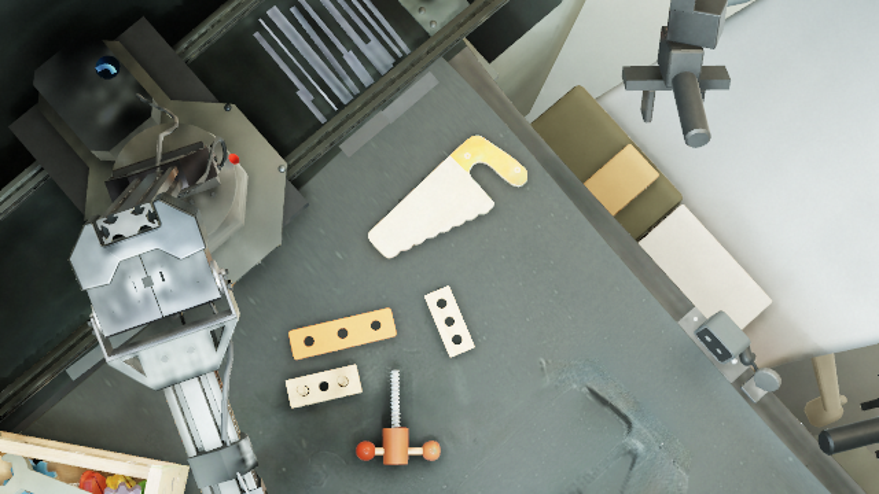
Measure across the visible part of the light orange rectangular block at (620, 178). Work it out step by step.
Actual size ≈ 5.4 cm
Opposite edges: (607, 162), (636, 196)
Size in pixels = sqrt((636 - 607)^2 + (196 - 162)^2) = 45 px
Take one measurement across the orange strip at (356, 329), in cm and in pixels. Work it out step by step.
Actual size ≈ 11.0 cm
Opposite edges: (291, 345), (394, 321)
Size in pixels = sqrt((394 - 291)^2 + (345 - 321)^2) = 106 px
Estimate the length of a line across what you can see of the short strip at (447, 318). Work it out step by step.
Actual size ≈ 7.0 cm
Opposite edges: (436, 291), (462, 352)
Size in pixels = sqrt((462 - 436)^2 + (352 - 291)^2) = 66 px
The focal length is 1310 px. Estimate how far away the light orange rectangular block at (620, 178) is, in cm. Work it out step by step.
Distance from the camera = focal length * actual size / size in pixels = 1310 * 5.4 / 45 = 157.2 cm
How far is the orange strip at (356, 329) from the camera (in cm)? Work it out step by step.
Distance from the camera = focal length * actual size / size in pixels = 1310 * 11.0 / 106 = 135.9 cm
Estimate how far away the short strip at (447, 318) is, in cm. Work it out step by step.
Distance from the camera = focal length * actual size / size in pixels = 1310 * 7.0 / 66 = 138.9 cm
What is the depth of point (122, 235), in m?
0.945
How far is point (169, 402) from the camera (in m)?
0.964
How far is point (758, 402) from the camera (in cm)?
136.5
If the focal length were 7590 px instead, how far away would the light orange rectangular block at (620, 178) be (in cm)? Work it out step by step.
Distance from the camera = focal length * actual size / size in pixels = 7590 * 5.4 / 45 = 910.8 cm
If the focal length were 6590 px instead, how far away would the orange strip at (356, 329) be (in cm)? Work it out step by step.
Distance from the camera = focal length * actual size / size in pixels = 6590 * 11.0 / 106 = 683.9 cm
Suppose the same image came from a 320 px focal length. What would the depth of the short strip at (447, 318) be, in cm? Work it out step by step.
Distance from the camera = focal length * actual size / size in pixels = 320 * 7.0 / 66 = 33.9 cm
